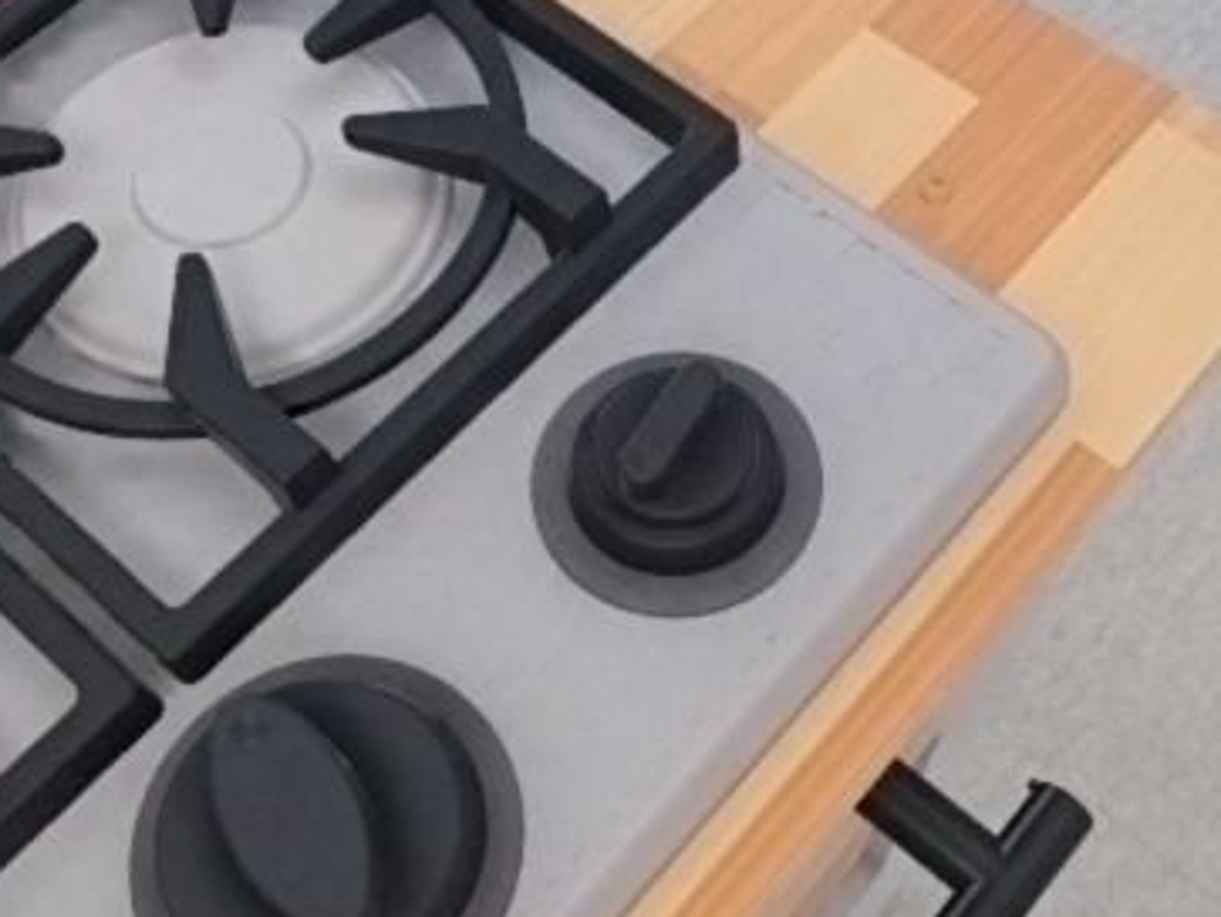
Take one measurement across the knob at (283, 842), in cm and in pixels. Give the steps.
True span ~ 4.6 cm
Endpoints: (155, 842), (484, 842)
Apparent span = 484 - 155 = 329 px
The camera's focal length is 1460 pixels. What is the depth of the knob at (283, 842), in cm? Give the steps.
Distance = focal length * true span / apparent span = 1460 * 4.6 / 329 = 20.4 cm
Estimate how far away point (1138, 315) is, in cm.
27.0
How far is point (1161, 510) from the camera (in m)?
0.838
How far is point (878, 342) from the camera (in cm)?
25.4
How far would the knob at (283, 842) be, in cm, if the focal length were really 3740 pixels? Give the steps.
Distance = focal length * true span / apparent span = 3740 * 4.6 / 329 = 52.3 cm
